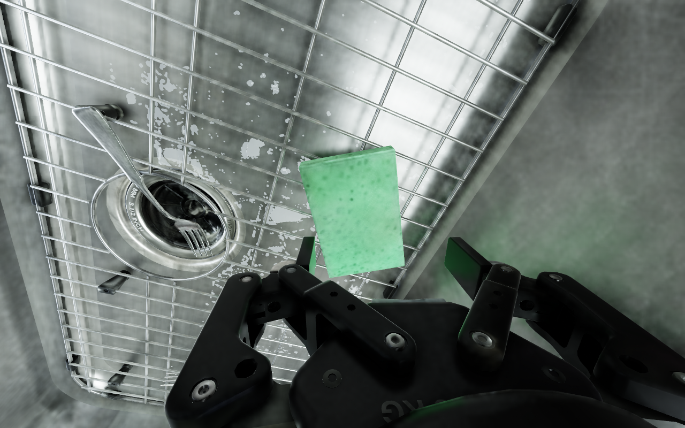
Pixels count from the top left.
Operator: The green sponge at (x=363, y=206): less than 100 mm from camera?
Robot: no
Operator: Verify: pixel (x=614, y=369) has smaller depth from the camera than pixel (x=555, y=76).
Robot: yes
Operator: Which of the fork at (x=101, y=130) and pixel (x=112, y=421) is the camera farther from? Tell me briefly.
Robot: Pixel (x=112, y=421), I'd say.
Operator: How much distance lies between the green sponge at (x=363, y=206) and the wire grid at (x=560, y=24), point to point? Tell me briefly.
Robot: That's roughly 184 mm.
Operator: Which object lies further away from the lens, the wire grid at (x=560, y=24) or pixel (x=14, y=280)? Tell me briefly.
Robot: Pixel (x=14, y=280) is farther.
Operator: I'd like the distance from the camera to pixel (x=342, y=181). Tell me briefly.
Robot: Depth: 197 mm.
